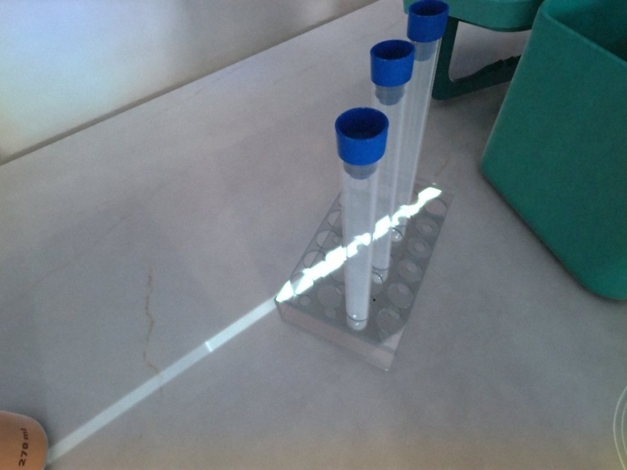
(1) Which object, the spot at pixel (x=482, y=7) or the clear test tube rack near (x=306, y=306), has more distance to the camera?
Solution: the spot at pixel (x=482, y=7)
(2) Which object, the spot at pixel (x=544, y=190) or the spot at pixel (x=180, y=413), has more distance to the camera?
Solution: the spot at pixel (x=544, y=190)
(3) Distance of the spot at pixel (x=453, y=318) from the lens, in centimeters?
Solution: 23.3cm
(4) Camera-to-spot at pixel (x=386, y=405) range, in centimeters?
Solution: 20.6cm
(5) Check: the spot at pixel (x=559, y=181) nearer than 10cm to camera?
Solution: no
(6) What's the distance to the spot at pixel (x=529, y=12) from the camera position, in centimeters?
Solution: 22.7cm
